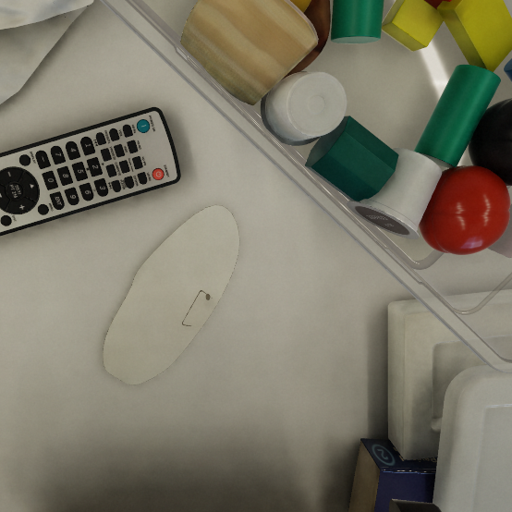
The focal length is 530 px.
Prompt: Shift the hand to face the dark green block near <365, 175>: how much over and up or down?
Response: Right 113 mm and up 61 mm

Prompt: In the gripper's own coordinates, how far up or down is the black silver remote control near <128, 151> from its approach axis?
Response: Up 76 mm

Prompt: Which way must you shift to be aligned with the red ball near <470, 220>: left or right?
Response: Right

Prompt: need to line up on the white coffee pod near <313, 100>, how much each way
Response: Right 77 mm and up 105 mm

Prompt: For the fingertips, which is closer: pixel <242, 97> or pixel <119, 469>?
Response: Pixel <242, 97>

Prompt: the move, not forward, that aims the claw at pixel <142, 138>?
Response: Left 26 mm and up 84 mm

